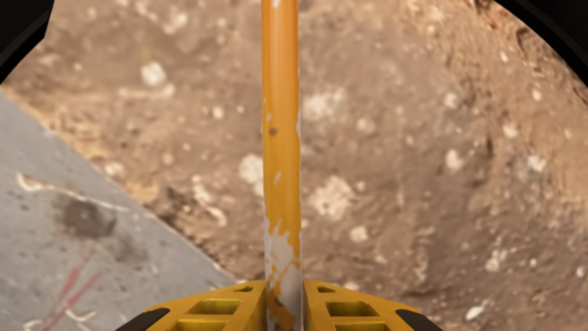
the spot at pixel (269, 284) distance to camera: 7.6 centimetres
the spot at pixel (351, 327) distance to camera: 5.4 centimetres
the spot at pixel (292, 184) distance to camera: 6.9 centimetres
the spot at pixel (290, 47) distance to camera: 6.2 centimetres
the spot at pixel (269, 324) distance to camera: 8.0 centimetres
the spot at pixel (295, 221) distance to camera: 7.2 centimetres
